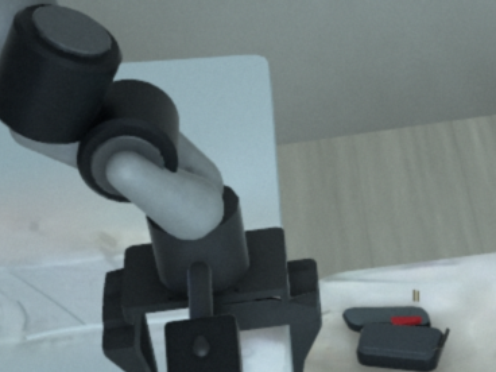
I'm curious how long the black rounded case seen at column 413, row 355 is. I need it in feet.

About 0.2 ft

